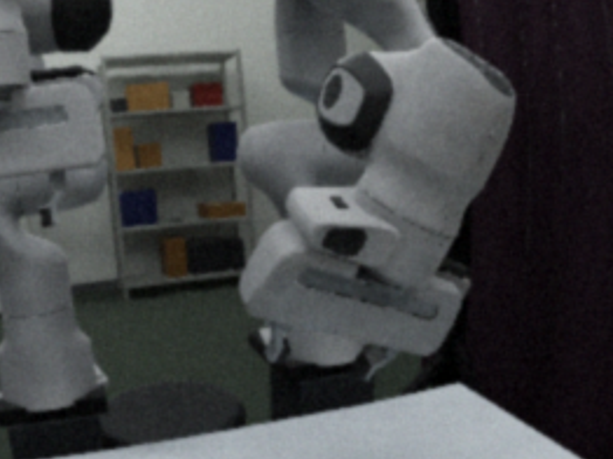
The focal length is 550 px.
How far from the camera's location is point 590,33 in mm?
1537

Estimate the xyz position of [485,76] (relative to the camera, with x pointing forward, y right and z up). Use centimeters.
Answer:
(37.0, 12.9, 10.8)

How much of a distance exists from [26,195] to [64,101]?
317 mm

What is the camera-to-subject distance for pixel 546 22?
5.639 feet

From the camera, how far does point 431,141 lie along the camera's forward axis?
15.01 inches

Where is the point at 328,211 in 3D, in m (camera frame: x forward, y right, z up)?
(0.402, 0.016, 0.013)

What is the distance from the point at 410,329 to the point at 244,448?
30.0cm

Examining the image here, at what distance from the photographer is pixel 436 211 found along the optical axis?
0.399 m

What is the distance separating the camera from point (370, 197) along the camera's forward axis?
0.412 metres

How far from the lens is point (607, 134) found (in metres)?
1.529

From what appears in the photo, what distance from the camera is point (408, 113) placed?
392mm

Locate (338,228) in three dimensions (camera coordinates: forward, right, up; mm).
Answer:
(391, 22, 1)

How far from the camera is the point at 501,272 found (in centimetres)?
203.3

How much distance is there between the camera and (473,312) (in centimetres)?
216.8
